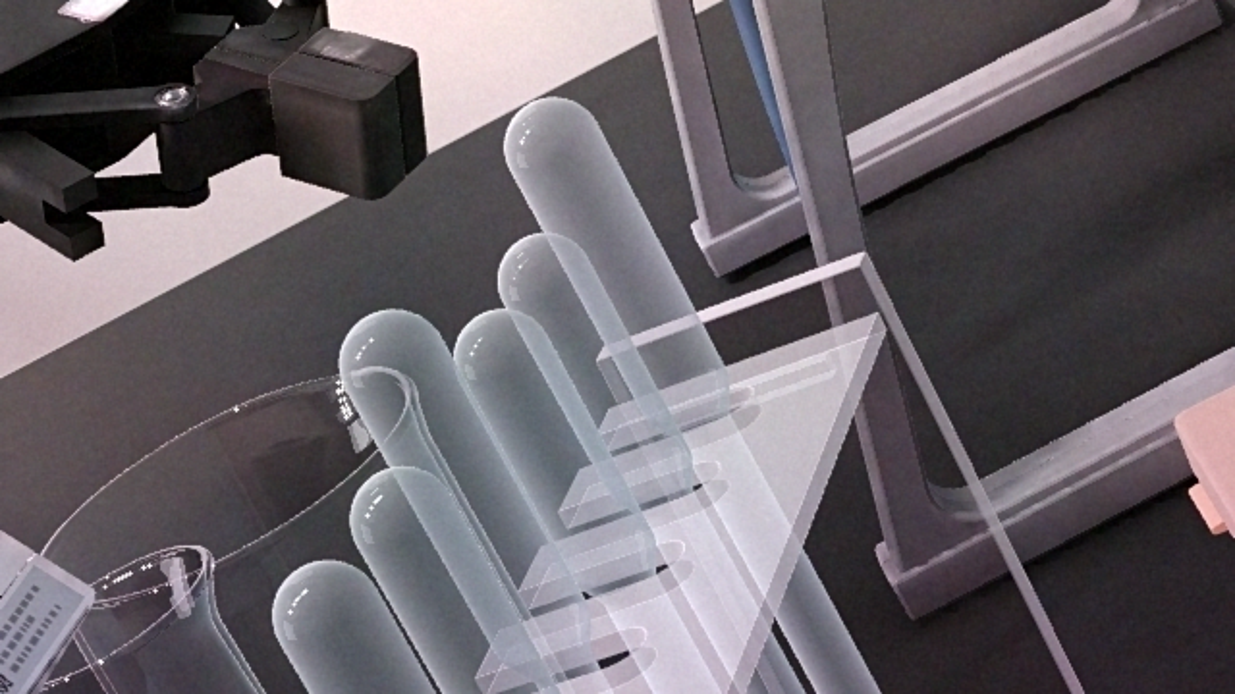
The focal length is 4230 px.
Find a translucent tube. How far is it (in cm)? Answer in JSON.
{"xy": [458, 592], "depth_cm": 52.7}
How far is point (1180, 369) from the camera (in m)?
1.027
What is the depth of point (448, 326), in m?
1.327
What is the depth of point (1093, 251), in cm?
112.3
